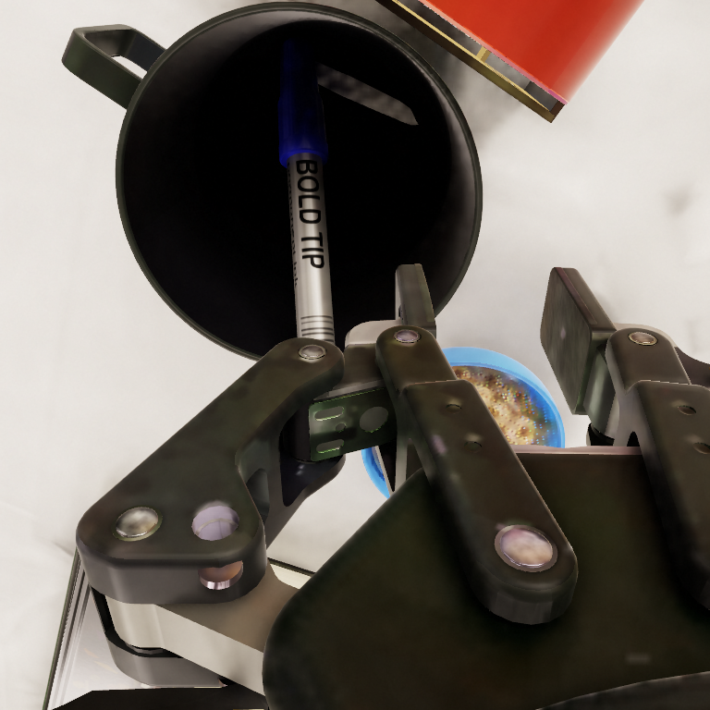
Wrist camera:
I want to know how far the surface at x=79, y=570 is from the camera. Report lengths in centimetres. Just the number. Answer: 39.8
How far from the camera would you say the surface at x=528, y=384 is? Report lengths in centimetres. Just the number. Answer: 29.6
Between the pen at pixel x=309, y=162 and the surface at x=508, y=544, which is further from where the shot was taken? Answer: pen at pixel x=309, y=162
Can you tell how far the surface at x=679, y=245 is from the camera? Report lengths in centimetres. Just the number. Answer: 29.7
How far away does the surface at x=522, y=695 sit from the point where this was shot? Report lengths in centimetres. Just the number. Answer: 6.4
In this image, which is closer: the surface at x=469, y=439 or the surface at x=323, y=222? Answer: surface at x=469, y=439
